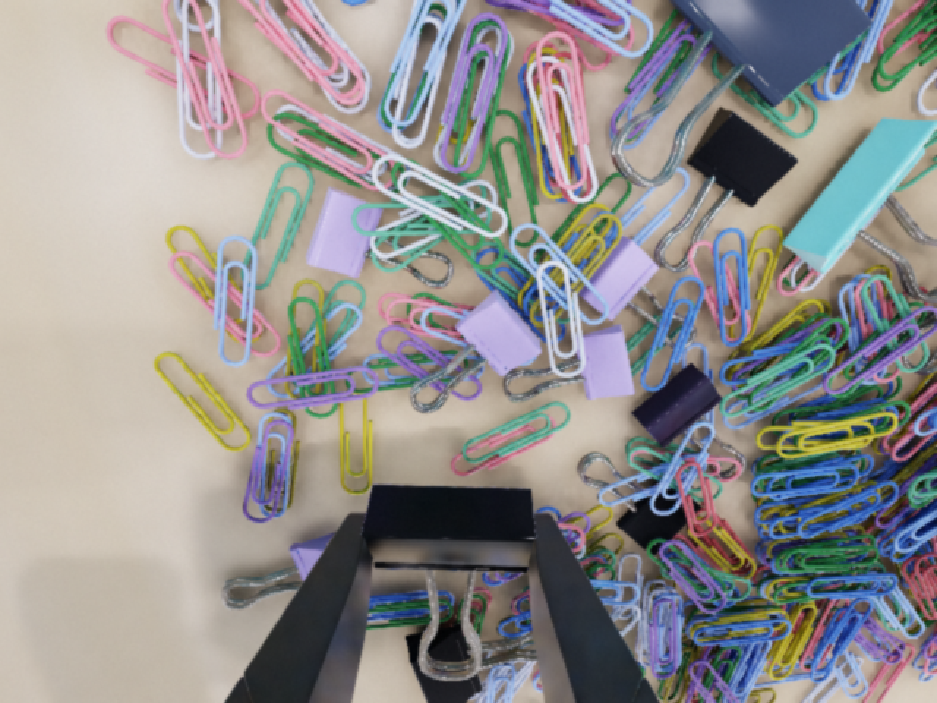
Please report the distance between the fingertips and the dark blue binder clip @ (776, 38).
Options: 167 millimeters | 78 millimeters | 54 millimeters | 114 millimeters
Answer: 114 millimeters
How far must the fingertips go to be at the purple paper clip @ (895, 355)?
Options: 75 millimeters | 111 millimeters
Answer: 111 millimeters
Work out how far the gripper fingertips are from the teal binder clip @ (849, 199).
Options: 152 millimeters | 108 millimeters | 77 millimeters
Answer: 108 millimeters
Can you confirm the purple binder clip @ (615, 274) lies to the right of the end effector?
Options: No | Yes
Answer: Yes
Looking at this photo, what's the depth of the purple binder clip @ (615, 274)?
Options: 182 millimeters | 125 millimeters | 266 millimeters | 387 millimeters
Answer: 125 millimeters
